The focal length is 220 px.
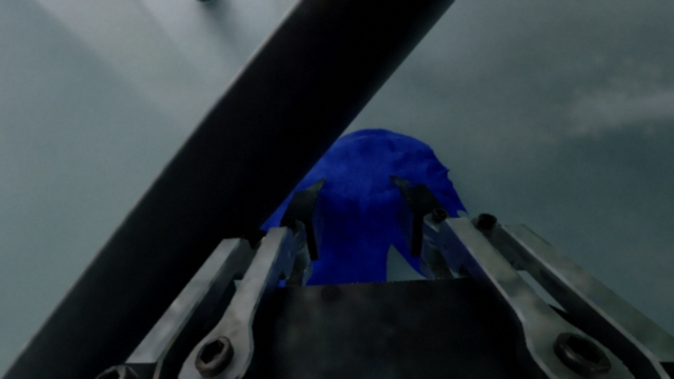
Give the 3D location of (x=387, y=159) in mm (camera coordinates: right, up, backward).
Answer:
(32, 19, -138)

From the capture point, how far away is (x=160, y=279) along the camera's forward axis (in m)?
0.063

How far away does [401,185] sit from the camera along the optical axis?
0.103 m

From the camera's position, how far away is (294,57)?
0.068 meters

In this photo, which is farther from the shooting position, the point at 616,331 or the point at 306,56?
the point at 306,56

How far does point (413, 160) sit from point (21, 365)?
0.180 metres

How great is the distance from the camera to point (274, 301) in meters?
0.050

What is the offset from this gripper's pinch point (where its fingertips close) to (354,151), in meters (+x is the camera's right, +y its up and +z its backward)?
(-0.001, 0.020, -0.005)

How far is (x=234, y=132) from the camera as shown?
0.219 feet

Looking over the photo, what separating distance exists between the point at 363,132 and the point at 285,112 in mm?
106

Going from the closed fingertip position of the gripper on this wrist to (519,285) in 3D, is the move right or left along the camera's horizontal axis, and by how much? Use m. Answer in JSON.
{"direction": "right", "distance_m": 0.021}

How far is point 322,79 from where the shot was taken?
66 millimetres

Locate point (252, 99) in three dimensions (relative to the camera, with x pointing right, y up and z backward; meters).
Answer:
(-0.027, 0.028, -0.068)

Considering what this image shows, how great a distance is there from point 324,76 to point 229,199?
4.7 centimetres

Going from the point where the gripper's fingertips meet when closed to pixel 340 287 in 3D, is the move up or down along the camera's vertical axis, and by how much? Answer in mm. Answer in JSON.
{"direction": "down", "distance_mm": 29}

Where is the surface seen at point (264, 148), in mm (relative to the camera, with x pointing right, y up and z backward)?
(-22, 12, -65)

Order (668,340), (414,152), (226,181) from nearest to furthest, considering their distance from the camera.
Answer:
1. (668,340)
2. (226,181)
3. (414,152)

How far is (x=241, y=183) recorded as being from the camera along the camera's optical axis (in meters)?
0.065

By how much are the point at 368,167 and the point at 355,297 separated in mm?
97

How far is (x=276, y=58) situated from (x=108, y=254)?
8.0 cm

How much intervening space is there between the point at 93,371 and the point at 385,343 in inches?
3.42

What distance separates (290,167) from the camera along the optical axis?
71mm

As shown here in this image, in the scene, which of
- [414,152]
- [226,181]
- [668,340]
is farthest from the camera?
[414,152]

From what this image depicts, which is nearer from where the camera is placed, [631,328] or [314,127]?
[631,328]

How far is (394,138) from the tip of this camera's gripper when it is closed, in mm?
46

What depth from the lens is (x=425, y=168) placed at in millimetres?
136

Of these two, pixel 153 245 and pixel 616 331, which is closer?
pixel 616 331
